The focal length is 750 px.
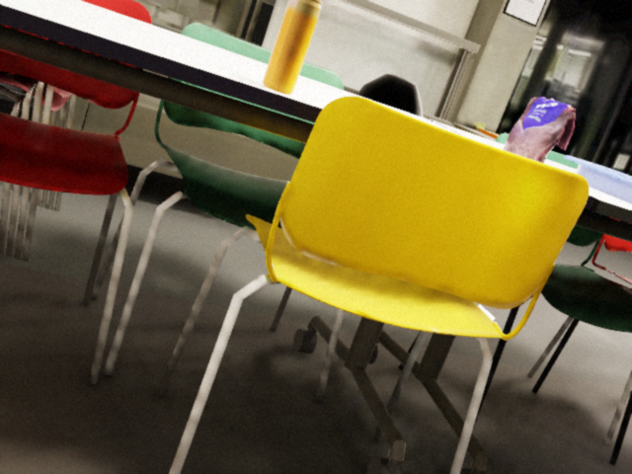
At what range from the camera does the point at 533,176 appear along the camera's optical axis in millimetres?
1149

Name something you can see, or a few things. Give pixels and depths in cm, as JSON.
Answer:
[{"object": "bag", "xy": [528, 133], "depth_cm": 148.0}, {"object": "green chair", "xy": [577, 291], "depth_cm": 204.0}, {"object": "orange drink container", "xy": [300, 24], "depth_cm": 117.4}, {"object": "yellow chair", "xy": [376, 251], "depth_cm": 116.2}]

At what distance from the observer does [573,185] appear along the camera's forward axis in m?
1.194

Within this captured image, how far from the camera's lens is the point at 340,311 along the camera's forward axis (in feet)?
6.075

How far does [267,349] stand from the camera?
209.4 centimetres

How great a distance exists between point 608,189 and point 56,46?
3.788ft

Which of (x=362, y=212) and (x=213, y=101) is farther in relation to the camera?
(x=213, y=101)

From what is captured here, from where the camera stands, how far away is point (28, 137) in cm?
157.6

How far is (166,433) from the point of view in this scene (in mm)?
1530

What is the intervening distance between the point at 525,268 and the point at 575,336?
91.96 inches

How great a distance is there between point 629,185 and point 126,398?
1.152 m

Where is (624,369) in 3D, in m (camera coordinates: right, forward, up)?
(1.293, 3.159, -0.557)

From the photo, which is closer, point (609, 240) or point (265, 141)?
point (265, 141)

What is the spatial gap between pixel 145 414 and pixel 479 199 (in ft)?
2.795

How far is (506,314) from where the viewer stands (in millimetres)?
3340

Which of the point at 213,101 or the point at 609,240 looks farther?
the point at 609,240

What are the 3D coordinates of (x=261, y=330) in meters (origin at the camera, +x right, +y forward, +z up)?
(-0.160, 2.206, -0.273)

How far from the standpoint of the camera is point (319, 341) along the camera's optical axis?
2283 millimetres
